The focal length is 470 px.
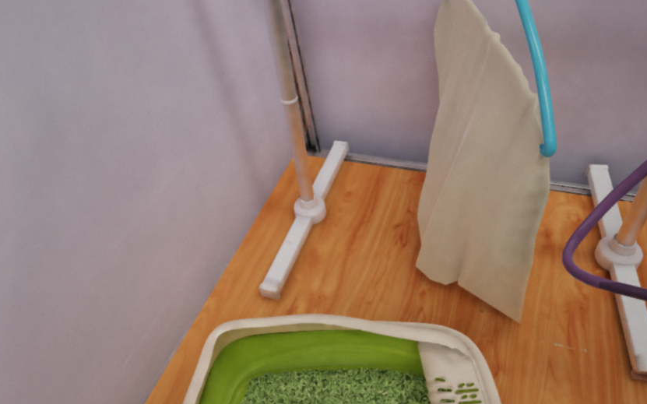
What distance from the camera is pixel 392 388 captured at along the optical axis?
62.9cm

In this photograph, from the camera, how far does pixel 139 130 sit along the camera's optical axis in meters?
0.579

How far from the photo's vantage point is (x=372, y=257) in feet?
2.606

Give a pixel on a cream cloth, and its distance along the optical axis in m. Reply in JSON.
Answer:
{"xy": [494, 171], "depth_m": 0.479}

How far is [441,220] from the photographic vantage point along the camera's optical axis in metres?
0.613

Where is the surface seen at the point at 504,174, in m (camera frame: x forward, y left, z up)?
(0.462, -0.177, 0.027)

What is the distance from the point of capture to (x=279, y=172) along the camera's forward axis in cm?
96.3

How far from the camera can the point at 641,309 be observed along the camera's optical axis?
25.26 inches

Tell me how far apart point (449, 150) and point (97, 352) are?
51.4 cm

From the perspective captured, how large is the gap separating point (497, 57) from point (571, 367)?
41.9 cm

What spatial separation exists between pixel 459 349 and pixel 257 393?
281 millimetres

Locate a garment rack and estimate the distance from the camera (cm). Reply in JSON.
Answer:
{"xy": [311, 198], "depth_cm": 83.9}

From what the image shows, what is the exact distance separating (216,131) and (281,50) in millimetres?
179

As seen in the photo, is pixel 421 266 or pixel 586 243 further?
pixel 586 243

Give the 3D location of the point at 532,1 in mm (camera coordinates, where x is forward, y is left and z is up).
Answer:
(693, -308, 296)

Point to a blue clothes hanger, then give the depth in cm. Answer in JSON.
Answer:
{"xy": [550, 129], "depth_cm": 38.9}

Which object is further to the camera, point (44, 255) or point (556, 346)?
point (556, 346)

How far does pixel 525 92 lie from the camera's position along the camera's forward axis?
0.427 m

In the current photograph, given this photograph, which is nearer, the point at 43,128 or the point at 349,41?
the point at 43,128

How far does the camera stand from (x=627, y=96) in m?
0.746
